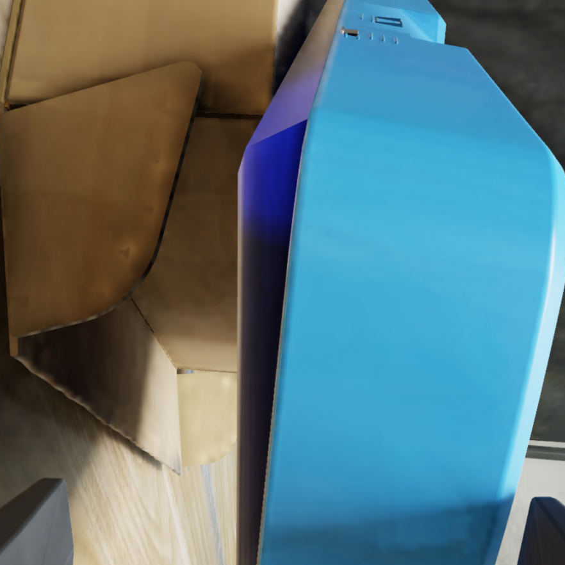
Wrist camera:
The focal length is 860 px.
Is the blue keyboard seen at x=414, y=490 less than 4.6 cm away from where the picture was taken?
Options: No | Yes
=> No
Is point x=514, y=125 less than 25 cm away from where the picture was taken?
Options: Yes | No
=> Yes
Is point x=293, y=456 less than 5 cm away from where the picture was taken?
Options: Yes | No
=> No
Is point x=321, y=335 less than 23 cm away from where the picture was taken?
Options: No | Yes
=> Yes
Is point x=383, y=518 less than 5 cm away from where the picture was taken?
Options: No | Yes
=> No
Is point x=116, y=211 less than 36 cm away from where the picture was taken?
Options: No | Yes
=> Yes
